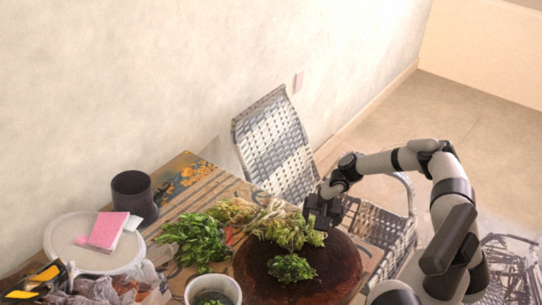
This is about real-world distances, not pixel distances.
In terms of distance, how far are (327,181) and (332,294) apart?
1.060ft

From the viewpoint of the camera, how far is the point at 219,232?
1.665m

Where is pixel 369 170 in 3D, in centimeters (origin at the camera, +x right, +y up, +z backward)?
(26.5, -4.8, -145.8)

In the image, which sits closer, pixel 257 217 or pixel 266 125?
pixel 257 217

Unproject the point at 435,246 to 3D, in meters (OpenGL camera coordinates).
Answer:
(0.267, -0.152, -0.879)

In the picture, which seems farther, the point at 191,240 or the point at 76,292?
the point at 191,240

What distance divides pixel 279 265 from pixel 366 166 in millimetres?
397

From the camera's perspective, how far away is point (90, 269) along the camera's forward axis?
57.40 inches

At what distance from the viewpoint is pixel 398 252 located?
2.400 m

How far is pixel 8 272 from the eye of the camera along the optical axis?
1472 millimetres

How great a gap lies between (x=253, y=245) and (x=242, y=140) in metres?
0.651

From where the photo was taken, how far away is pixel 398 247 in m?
2.400

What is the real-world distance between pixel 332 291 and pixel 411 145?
0.487 m

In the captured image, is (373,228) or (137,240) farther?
(373,228)

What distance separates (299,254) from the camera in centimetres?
164.9

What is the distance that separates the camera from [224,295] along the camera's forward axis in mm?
1515

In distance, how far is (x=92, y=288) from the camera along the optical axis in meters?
1.401
